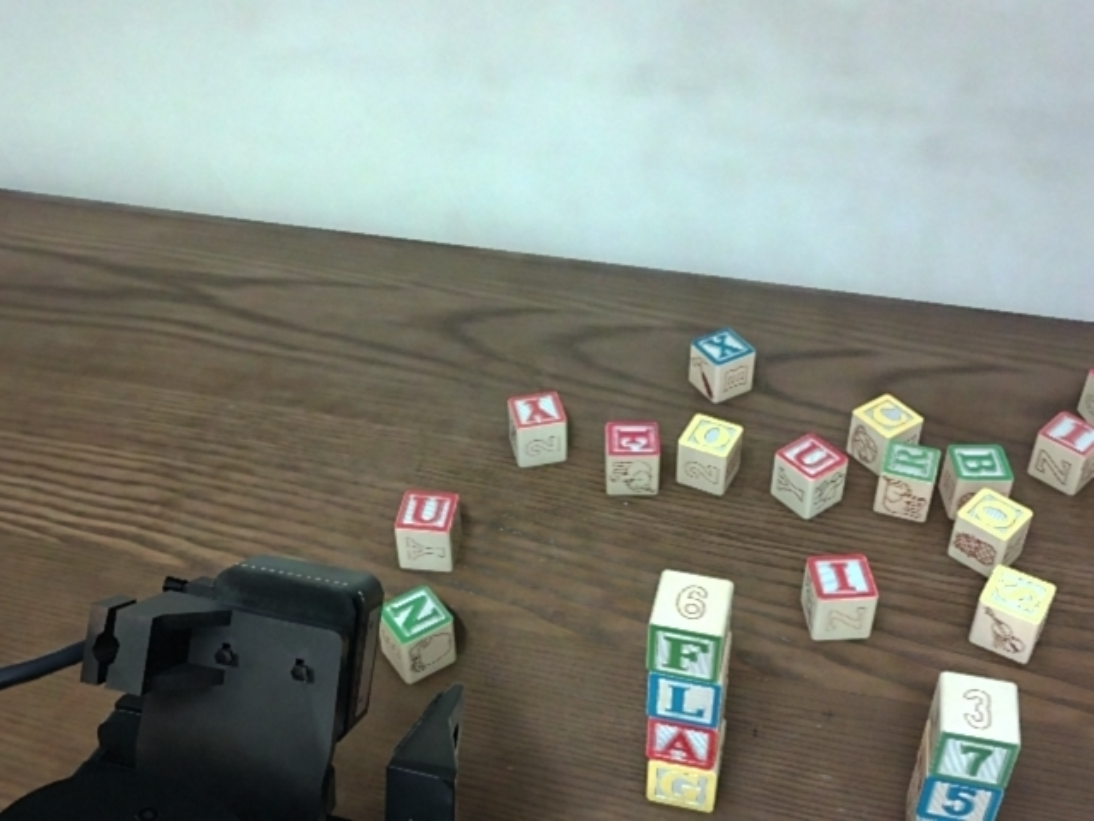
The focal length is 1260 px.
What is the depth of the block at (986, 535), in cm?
68.6
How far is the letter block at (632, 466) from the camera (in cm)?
71.8
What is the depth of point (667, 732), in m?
0.539
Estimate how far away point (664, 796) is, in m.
0.567
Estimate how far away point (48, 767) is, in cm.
59.1
